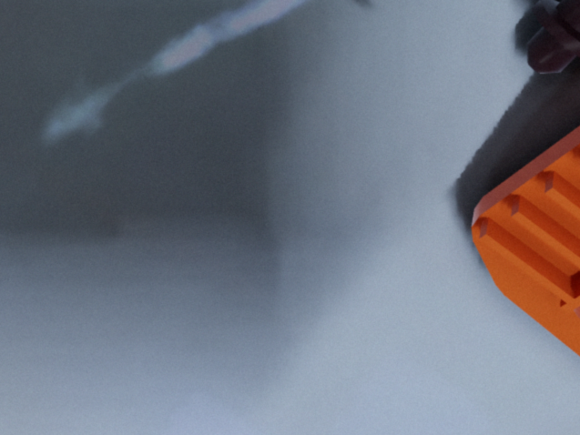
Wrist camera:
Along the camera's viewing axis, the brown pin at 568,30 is 13 cm out.
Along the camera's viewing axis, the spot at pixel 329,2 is 14 cm out.
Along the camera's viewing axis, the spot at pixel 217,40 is 14 cm out.
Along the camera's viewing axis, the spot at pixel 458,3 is 14 cm out.
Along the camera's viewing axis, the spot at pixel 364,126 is 14 cm out.
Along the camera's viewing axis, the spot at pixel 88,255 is 15 cm out.
